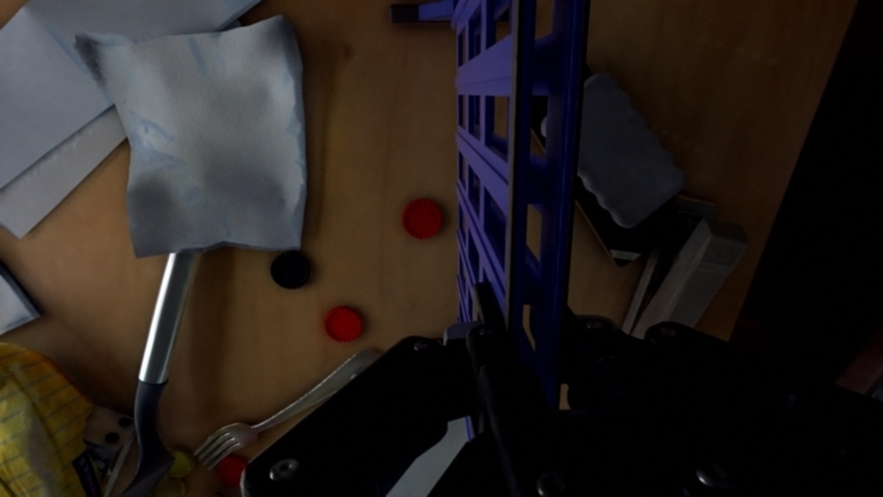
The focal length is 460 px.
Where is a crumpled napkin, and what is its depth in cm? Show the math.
Pixel: (170, 95)
Edge pixels: (195, 33), (231, 246)
Apparent span = sqrt((231 - 195)^2 + (246 - 33)^2) = 216 px
Real span: about 15.0 cm
Depth = focal length * real span / apparent span = 460 * 15.0 / 216 = 31.9 cm
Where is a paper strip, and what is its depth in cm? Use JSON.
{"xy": [55, 166], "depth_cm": 34.4}
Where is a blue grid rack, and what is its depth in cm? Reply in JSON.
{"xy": [512, 272], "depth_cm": 12.7}
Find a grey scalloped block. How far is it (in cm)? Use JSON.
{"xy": [630, 174], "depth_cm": 32.5}
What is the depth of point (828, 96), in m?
1.096
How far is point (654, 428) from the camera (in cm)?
8.3
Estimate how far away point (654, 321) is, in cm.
37.5
